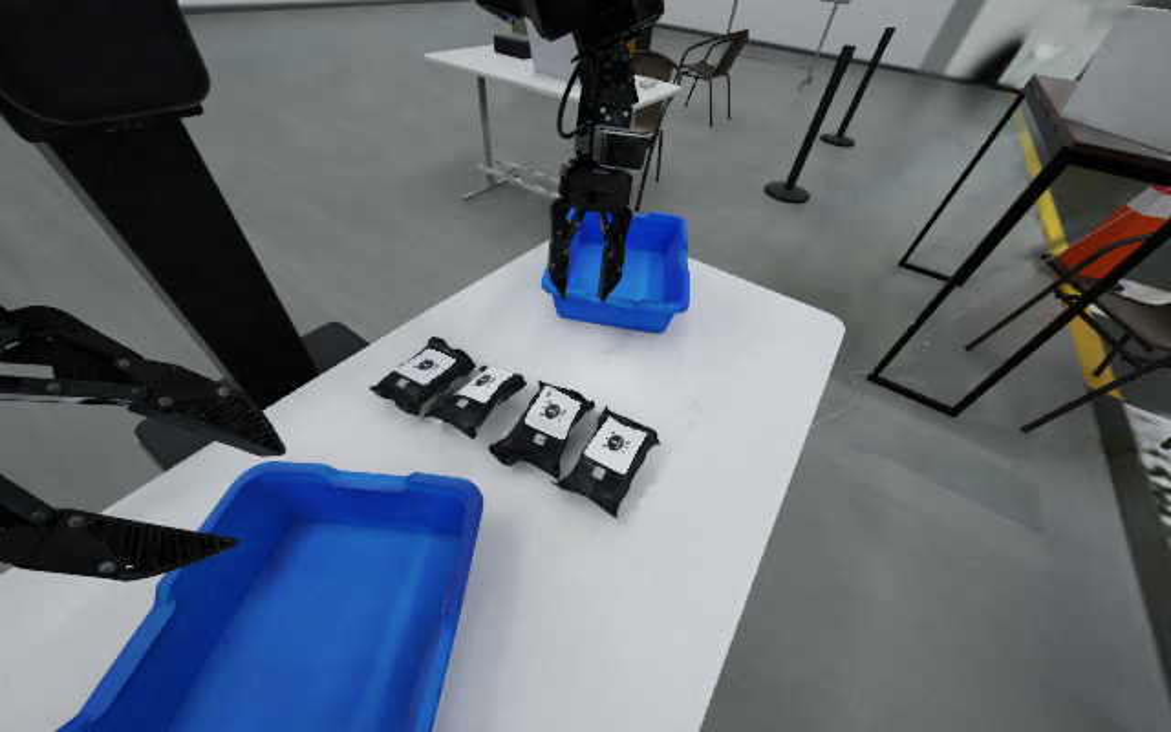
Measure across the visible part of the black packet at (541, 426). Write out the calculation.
Actual size ~ 10.5 cm
Opposite edges: (525, 460), (560, 388)
Size in the image = sqrt((560 - 525)**2 + (460 - 388)**2) = 80 px
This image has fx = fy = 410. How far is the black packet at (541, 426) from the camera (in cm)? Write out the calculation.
Distance from the camera = focal length * actual size / size in the image = 410 * 10.5 / 80 = 53.8 cm
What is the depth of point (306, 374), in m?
0.999
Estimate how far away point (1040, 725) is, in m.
0.976
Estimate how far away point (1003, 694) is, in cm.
101.4
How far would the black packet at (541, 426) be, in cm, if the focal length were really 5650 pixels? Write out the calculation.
Distance from the camera = focal length * actual size / size in the image = 5650 * 10.5 / 80 = 741.6 cm
